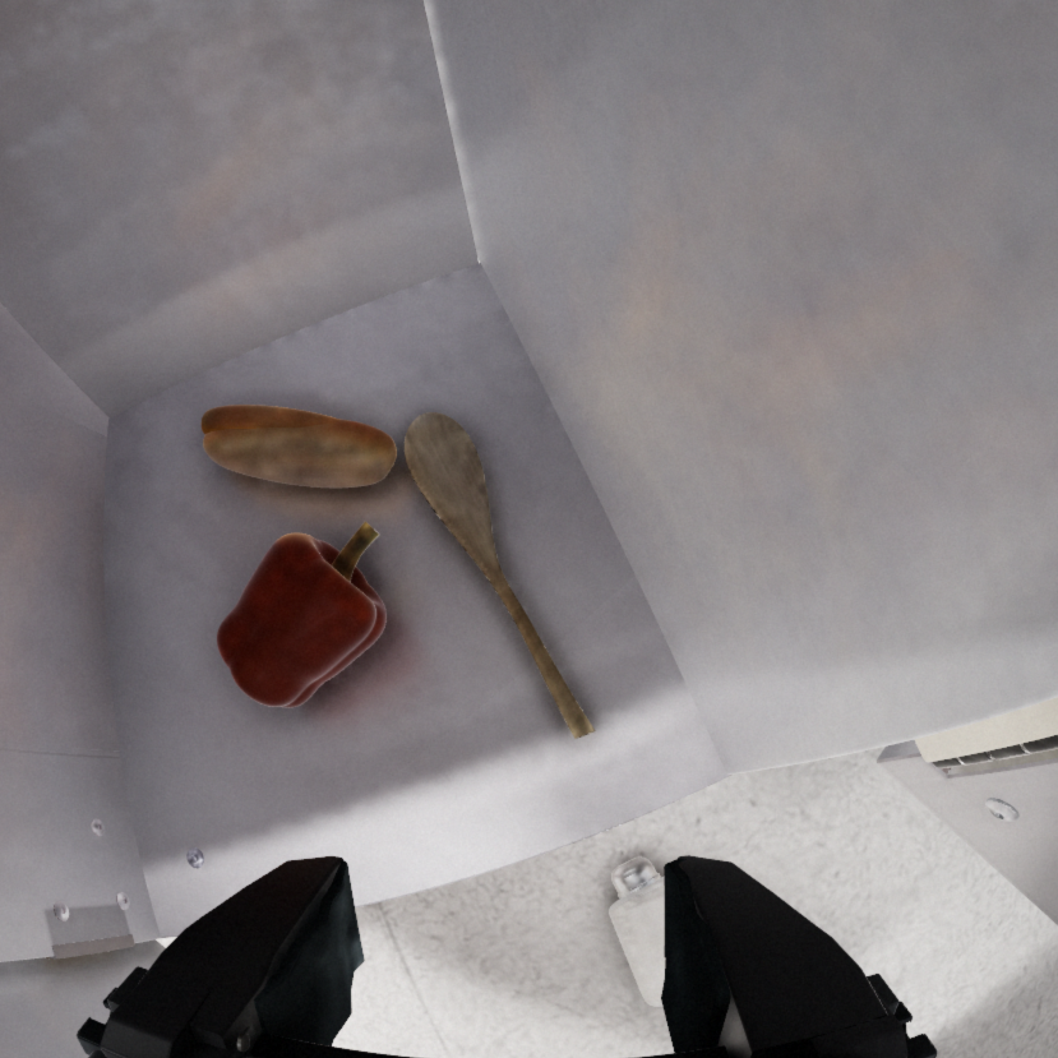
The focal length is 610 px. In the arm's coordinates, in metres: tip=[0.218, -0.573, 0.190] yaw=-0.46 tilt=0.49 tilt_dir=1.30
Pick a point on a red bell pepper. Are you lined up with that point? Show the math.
Red bell pepper: at (341, 615)
Where the gripper would land: (548, 849)
Error right in the picture ≈ -0.061 m
Error up in the picture ≈ 0.073 m
Picture right, in the arm's axes = (cos(yaw), sin(yaw)) = (cos(-0.46), sin(-0.46)) = (0.896, -0.444)
Picture up, in the arm's axes = (-sin(yaw), cos(yaw)) = (0.444, 0.896)
Move = error right × picture right + error up × picture up = -0.061 × (0.896, -0.444) + 0.073 × (0.444, 0.896) = (-0.022, 0.092) m
Target = tip + move = (0.218, -0.573) + (-0.022, 0.092) = (0.196, -0.481) m
Distance to move = √((-0.022)² + 0.092²) = 0.095 m
Lined up (within 0.02 m)? 0.095 ≥ 0.02, so no
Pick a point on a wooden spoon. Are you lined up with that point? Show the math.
Wooden spoon: at (456, 489)
Where the gripper would land: (548, 849)
Error right in the picture ≈ -0.036 m
Error up in the picture ≈ 0.138 m
Picture right, in the arm's axes = (cos(yaw), sin(yaw)) = (cos(-0.46), sin(-0.46)) = (0.896, -0.444)
Picture up, in the arm's axes = (-sin(yaw), cos(yaw)) = (0.444, 0.896)
Move = error right × picture right + error up × picture up = -0.036 × (0.896, -0.444) + 0.138 × (0.444, 0.896) = (0.029, 0.140) m
Target = tip + move = (0.218, -0.573) + (0.029, 0.140) = (0.247, -0.433) m
Distance to move = √(0.029² + 0.140²) = 0.143 m
Lined up (within 0.02 m)? 0.143 ≥ 0.02, so no
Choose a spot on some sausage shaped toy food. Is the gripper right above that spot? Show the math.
Sausage shaped toy food: at (267, 453)
Where the gripper would land: (548, 849)
Error right in the picture ≈ -0.114 m
Error up in the picture ≈ 0.147 m
Picture right, in the arm's axes = (cos(yaw), sin(yaw)) = (cos(-0.46), sin(-0.46)) = (0.896, -0.444)
Picture up, in the arm's axes = (-sin(yaw), cos(yaw)) = (0.444, 0.896)
Move = error right × picture right + error up × picture up = -0.114 × (0.896, -0.444) + 0.147 × (0.444, 0.896) = (-0.037, 0.182) m
Target = tip + move = (0.218, -0.573) + (-0.037, 0.182) = (0.181, -0.391) m
Distance to move = √((-0.037)² + 0.182²) = 0.186 m
Lined up (within 0.02 m)? 0.186 ≥ 0.02, so no
